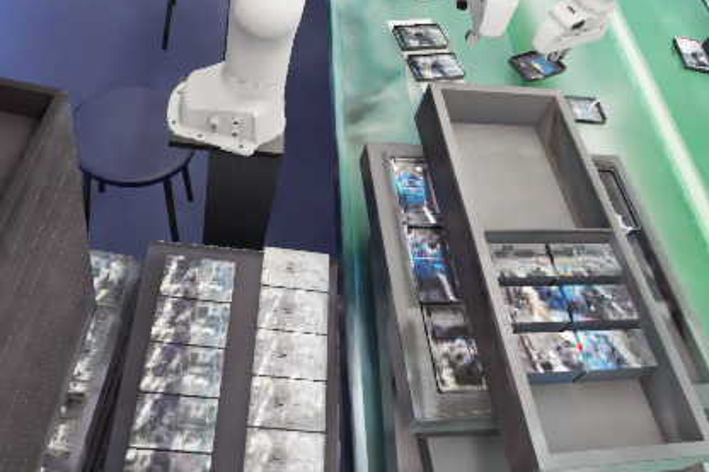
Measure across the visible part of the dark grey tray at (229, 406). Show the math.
Physical size ~ 30.5 cm
Edge pixels: (124, 356), (339, 356)
Apparent size = 339 - 124 = 215 px
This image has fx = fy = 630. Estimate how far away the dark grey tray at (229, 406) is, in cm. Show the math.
Distance = focal length * physical size / apparent size = 630 * 30.5 / 215 = 89.4 cm
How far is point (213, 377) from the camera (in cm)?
87.5
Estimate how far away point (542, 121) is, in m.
1.010
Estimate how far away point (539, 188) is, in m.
0.954
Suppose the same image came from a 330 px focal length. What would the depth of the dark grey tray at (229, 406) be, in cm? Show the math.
Distance = focal length * physical size / apparent size = 330 * 30.5 / 215 = 46.8 cm
